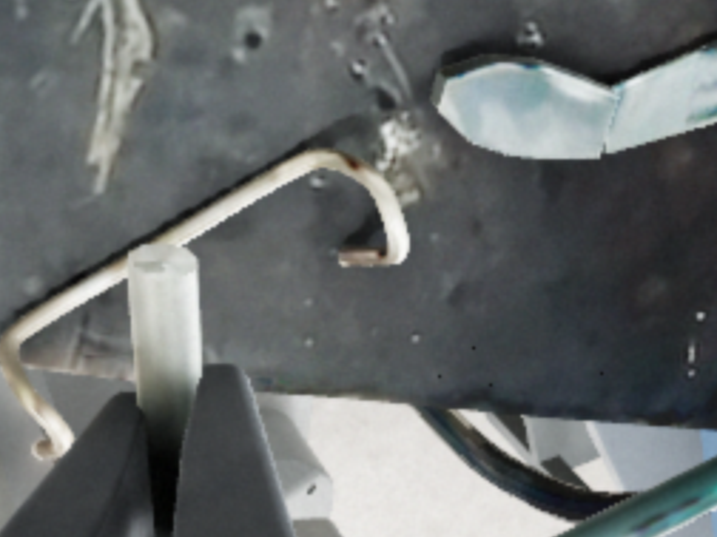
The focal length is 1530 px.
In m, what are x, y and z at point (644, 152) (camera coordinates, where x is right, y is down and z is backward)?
(0.068, -0.028, -0.368)

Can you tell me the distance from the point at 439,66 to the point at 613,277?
2.92 inches

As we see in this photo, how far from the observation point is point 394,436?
5.777 ft

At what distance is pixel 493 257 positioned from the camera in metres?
0.364

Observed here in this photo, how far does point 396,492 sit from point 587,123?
1473 mm

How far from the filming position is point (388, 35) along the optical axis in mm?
335

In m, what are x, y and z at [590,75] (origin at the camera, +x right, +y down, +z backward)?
(0.053, -0.044, -0.355)

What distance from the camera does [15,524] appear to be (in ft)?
0.331

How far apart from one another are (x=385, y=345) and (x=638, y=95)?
8.2 cm

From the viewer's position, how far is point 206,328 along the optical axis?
346 mm

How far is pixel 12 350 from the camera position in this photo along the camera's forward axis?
32.3cm

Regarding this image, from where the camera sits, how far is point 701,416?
0.404 metres

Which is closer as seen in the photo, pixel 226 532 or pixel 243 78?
pixel 226 532

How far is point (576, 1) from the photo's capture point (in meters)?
0.347

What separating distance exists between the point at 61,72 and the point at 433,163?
3.43 inches
